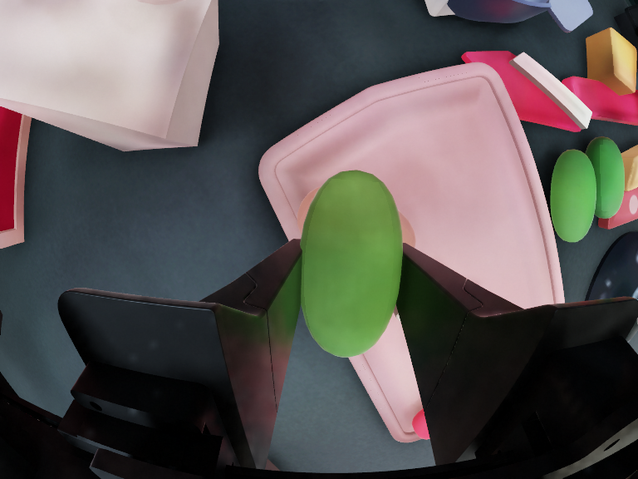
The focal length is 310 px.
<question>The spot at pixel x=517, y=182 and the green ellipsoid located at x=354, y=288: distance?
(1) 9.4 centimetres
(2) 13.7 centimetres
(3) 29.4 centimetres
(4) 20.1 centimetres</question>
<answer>(2)</answer>
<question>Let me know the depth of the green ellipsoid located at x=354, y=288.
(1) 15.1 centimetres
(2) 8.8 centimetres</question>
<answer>(2)</answer>
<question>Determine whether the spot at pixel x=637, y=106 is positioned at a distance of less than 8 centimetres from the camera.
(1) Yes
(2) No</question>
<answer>(2)</answer>
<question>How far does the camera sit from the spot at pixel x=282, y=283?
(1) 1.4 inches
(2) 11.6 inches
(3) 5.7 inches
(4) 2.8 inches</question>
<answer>(4)</answer>
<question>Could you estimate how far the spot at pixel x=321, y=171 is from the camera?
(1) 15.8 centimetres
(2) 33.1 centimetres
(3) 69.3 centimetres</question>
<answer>(1)</answer>
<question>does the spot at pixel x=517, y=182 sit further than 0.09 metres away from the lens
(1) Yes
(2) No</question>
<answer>(1)</answer>
